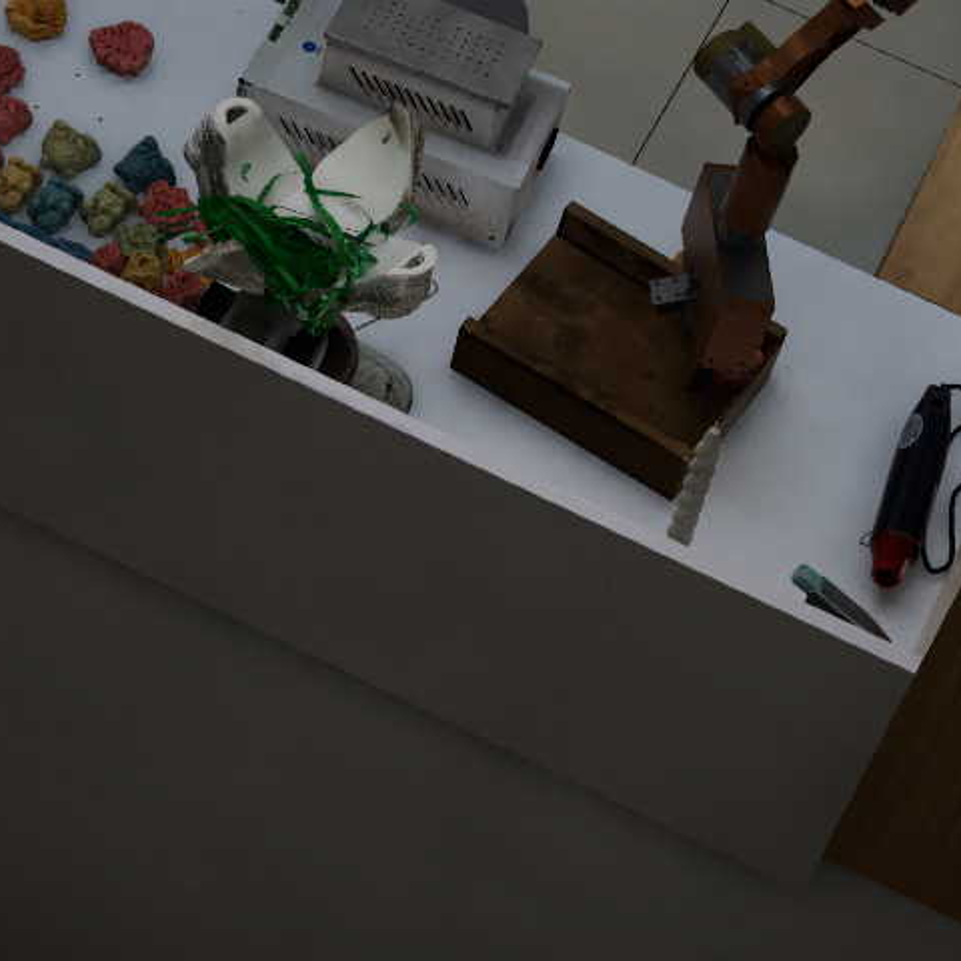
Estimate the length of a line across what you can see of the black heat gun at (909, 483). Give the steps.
Physical size ≈ 4.5 cm
Opposite edges: (887, 475), (936, 494)
Size in the image = √((936 - 887)² + (494 - 475)²) = 53 px
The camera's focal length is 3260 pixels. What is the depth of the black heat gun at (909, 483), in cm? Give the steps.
Depth = focal length × physical size / size in the image = 3260 × 4.5 / 53 = 276.8 cm
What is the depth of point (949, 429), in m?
2.820
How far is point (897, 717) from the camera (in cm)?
241.4
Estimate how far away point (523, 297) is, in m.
2.824
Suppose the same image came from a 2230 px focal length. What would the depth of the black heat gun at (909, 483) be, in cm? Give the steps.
Depth = focal length × physical size / size in the image = 2230 × 4.5 / 53 = 189.3 cm
